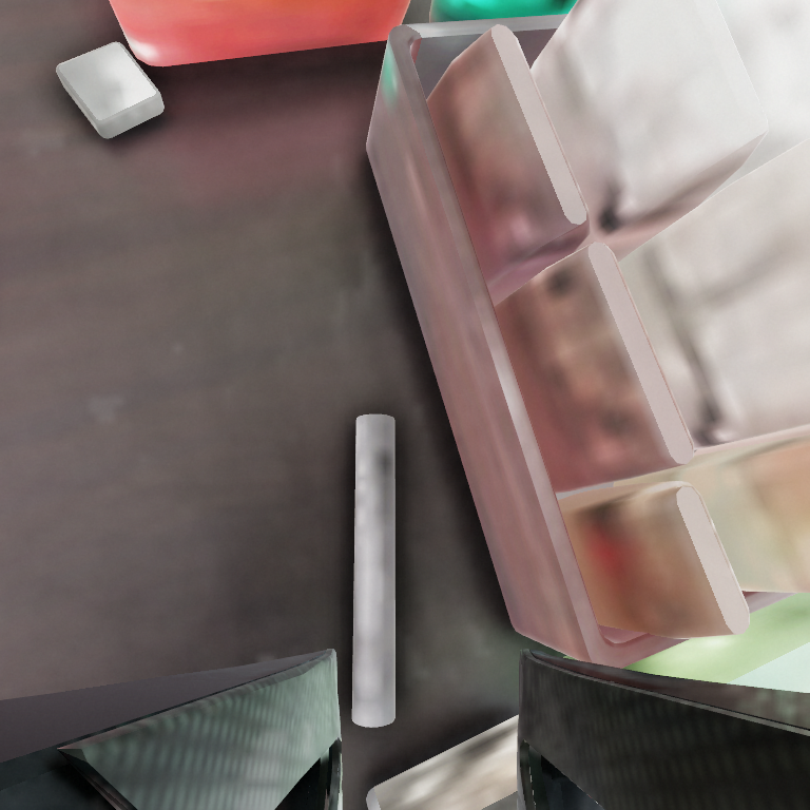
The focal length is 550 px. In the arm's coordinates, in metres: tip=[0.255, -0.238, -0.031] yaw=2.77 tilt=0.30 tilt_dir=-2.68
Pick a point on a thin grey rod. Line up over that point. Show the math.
Thin grey rod: at (382, 652)
Where the gripper would land: (366, 629)
Gap right in the image ≈ 0.003 m
Gap up in the image ≈ -0.005 m
Image right, in the arm's axes = (cos(yaw), sin(yaw)) = (cos(2.77), sin(2.77)) = (-0.932, 0.363)
Image up, in the arm's axes = (-sin(yaw), cos(yaw)) = (-0.363, -0.932)
Move = gap right · image right + gap up · image up = 0.003 · (-0.932, 0.363) + (-0.005) · (-0.363, -0.932) = (-0.001, 0.006) m
New position = tip + move = (0.255, -0.238) + (-0.001, 0.006) = (0.254, -0.232) m
Distance to move = √((-0.001)² + 0.006²) = 0.006 m
Lined up to begin with (within 0.02 m)? 0.006 < 0.02, so yes
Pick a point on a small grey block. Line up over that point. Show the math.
Small grey block: at (109, 102)
Where the gripper would land: (366, 629)
Gap right in the image ≈ -0.069 m
Gap up in the image ≈ 0.130 m
Image right, in the arm's axes = (cos(yaw), sin(yaw)) = (cos(2.77), sin(2.77)) = (-0.932, 0.363)
Image up, in the arm's axes = (-sin(yaw), cos(yaw)) = (-0.363, -0.932)
Move = gap right · image right + gap up · image up = -0.069 · (-0.932, 0.363) + 0.130 · (-0.363, -0.932) = (0.017, -0.146) m
New position = tip + move = (0.255, -0.238) + (0.017, -0.146) = (0.272, -0.384) m
Distance to move = √(0.017² + (-0.146)²) = 0.147 m
Lined up to begin with (within 0.02 m)? 0.147 ≥ 0.02, so no
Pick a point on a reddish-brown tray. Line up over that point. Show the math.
Reddish-brown tray: at (526, 565)
Where the gripper would land: (366, 629)
Gap right in the image ≈ 0.033 m
Gap up in the image ≈ 0.014 m
Image right, in the arm's axes = (cos(yaw), sin(yaw)) = (cos(2.77), sin(2.77)) = (-0.932, 0.363)
Image up, in the arm's axes = (-sin(yaw), cos(yaw)) = (-0.363, -0.932)
Move = gap right · image right + gap up · image up = 0.033 · (-0.932, 0.363) + 0.014 · (-0.363, -0.932) = (-0.036, -0.001) m
New position = tip + move = (0.255, -0.238) + (-0.036, -0.001) = (0.219, -0.239) m
Distance to move = √((-0.036)² + (-0.001)²) = 0.036 m
Lined up to begin with (within 0.02 m)? 0.036 ≥ 0.02, so no
